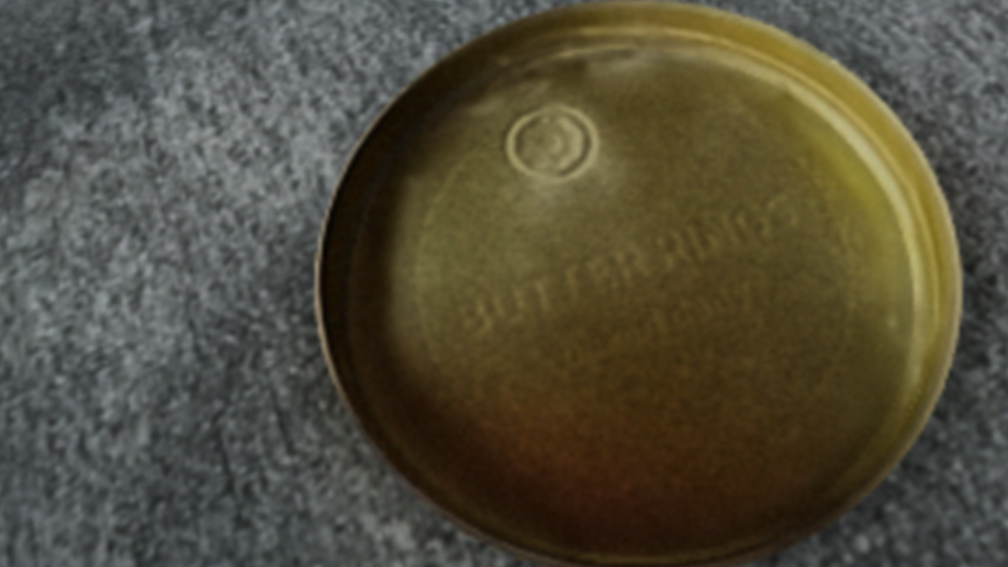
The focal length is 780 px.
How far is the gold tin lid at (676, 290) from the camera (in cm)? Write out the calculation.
True span ≈ 15.7 cm
Edges: (315, 290), (961, 290)
Span in pixels = 961 - 315 = 646 px
Depth = focal length · true span / span in pixels = 780 · 15.7 / 646 = 19.0 cm
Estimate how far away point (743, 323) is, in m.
0.19
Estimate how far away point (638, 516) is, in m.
0.17
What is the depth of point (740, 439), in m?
0.18
